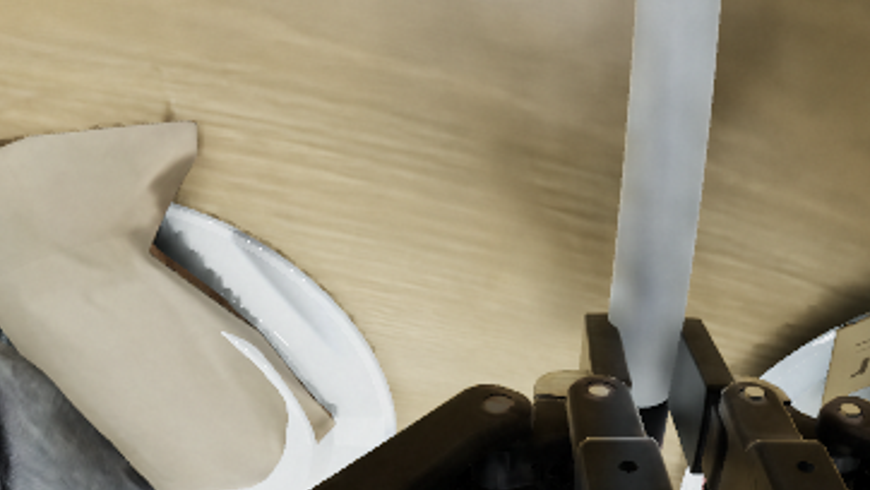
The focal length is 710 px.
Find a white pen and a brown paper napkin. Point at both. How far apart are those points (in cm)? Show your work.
White pen: pixel (671, 90), depth ~ 12.3 cm
Brown paper napkin: pixel (171, 399), depth ~ 23.7 cm
Difference across the image ~ 16.6 cm
Depth difference = 23.7 - 12.3 = 11.4 cm
Total distance = sqrt(difference across the image**2 + depth difference**2) = sqrt(16.6**2 + 11.4**2) = 20.1 cm
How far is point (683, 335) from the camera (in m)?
0.16
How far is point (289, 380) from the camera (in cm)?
23.1
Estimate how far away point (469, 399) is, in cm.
12.2
